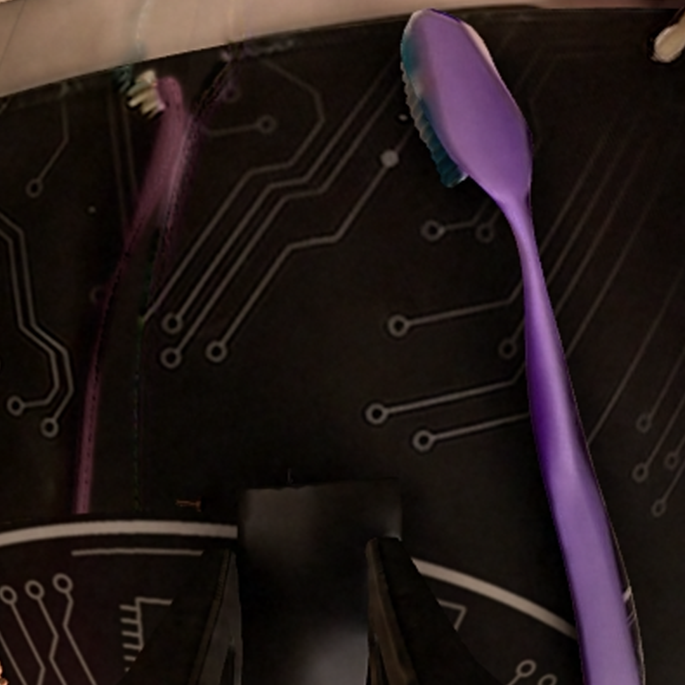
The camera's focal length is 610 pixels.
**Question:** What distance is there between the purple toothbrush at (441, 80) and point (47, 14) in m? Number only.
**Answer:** 0.08

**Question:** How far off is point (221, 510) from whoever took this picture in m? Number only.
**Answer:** 0.11

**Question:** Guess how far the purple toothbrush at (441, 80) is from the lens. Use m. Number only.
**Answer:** 0.09

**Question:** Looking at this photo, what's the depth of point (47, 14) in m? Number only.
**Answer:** 0.11

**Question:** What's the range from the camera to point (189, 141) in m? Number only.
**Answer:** 0.11

